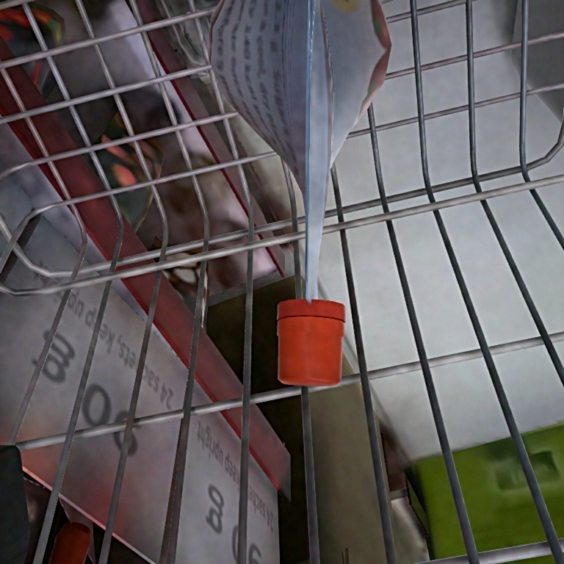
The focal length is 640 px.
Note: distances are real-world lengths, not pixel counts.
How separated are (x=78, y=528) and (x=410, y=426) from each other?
3.071ft

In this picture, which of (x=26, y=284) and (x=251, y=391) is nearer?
(x=26, y=284)

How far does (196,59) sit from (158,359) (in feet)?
1.277

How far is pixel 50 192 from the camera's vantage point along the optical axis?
1.236ft

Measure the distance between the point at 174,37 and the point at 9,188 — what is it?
14.67 inches

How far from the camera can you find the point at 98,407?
13.83 inches

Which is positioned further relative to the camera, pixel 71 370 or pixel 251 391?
pixel 251 391

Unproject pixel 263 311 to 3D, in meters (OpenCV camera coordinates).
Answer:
(-0.027, 0.043, 0.940)

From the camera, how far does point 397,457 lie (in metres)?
1.234

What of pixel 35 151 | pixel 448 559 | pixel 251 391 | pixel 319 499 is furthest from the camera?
pixel 251 391

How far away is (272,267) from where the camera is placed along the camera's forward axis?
794mm

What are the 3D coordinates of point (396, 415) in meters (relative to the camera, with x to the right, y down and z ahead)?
(0.207, 0.241, 1.166)

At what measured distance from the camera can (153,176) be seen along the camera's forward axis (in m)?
0.641

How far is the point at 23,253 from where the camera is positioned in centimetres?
32.1

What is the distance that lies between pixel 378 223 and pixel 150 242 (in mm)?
338

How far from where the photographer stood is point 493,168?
2.882 ft

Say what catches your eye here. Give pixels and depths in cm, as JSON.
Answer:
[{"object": "wire shopping cart", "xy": [192, 55], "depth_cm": 68.6}]

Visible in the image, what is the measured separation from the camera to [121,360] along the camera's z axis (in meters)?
0.390
